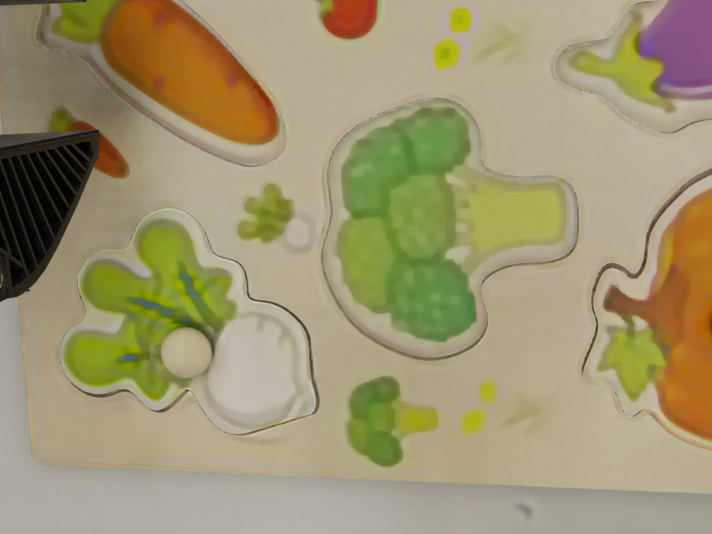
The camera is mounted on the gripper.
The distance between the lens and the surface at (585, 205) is 0.233 metres.
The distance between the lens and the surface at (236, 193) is 0.246 metres.
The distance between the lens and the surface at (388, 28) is 0.232 metres.
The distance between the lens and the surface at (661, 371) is 0.238 metres.
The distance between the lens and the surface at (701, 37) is 0.224 metres.
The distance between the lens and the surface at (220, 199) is 0.246 metres.
